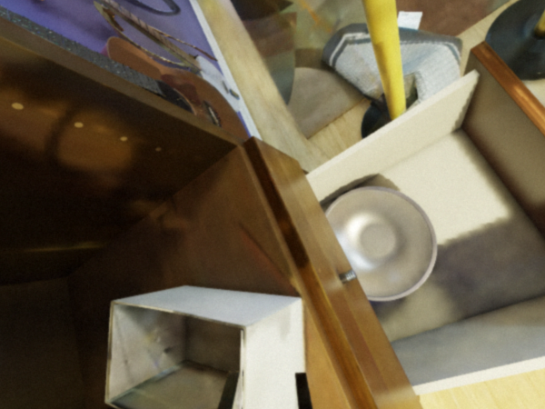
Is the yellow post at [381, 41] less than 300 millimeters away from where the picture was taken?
No.

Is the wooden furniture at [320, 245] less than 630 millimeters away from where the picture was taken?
Yes.

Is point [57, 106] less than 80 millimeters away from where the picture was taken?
No.

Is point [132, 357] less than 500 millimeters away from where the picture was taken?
Yes.

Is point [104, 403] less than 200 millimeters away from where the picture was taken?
No.

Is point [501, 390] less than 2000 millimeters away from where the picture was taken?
Yes.

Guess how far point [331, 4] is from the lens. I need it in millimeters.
Approximately 1429 millimeters.

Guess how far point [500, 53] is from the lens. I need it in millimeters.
Approximately 1032 millimeters.

